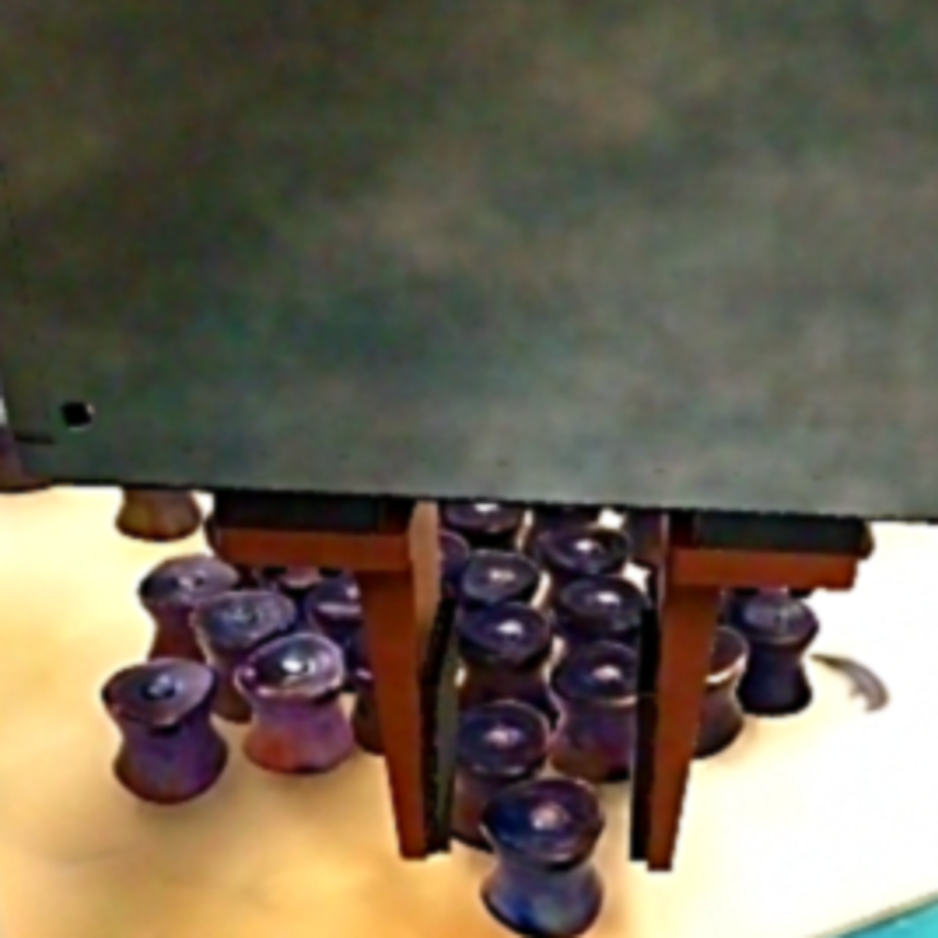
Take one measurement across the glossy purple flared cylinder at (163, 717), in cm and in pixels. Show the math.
True size ≈ 3.0 cm
Edges: (153, 661), (178, 801)
Size in the image = √((178 - 153)² + (801 - 661)²) = 142 px
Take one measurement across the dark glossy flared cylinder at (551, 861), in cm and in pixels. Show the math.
True size ≈ 1.9 cm
Edges: (493, 861), (595, 861)
Size in the image = 595 - 493 = 102 px
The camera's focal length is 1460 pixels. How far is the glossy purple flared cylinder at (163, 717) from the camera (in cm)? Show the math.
Distance = focal length × true size / size in the image = 1460 × 3.0 / 142 = 30.8 cm
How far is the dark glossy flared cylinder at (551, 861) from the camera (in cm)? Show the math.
Distance = focal length × true size / size in the image = 1460 × 1.9 / 102 = 27.2 cm
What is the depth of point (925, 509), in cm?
19.8
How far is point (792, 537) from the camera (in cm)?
20.5
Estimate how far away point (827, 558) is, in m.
0.206
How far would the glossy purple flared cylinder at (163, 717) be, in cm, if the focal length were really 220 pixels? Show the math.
Distance = focal length × true size / size in the image = 220 × 3.0 / 142 = 4.6 cm
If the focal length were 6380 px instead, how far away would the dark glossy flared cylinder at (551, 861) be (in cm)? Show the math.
Distance = focal length × true size / size in the image = 6380 × 1.9 / 102 = 118.8 cm
